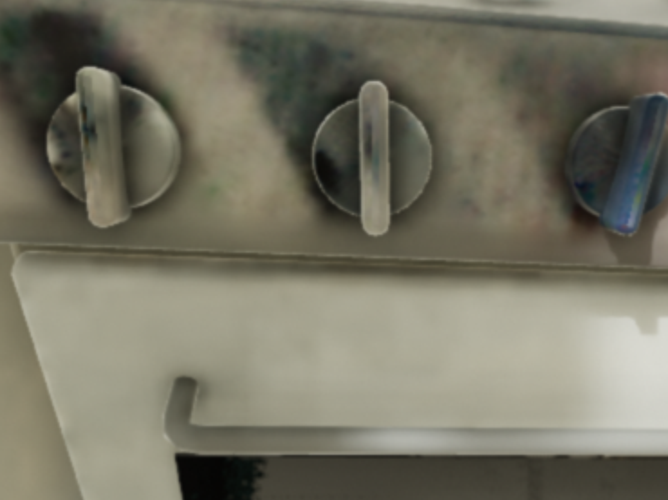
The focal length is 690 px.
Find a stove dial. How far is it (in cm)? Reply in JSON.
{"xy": [614, 150], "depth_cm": 23.8}
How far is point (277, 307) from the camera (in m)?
0.291
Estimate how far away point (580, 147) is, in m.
0.238
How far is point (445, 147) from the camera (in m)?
0.241
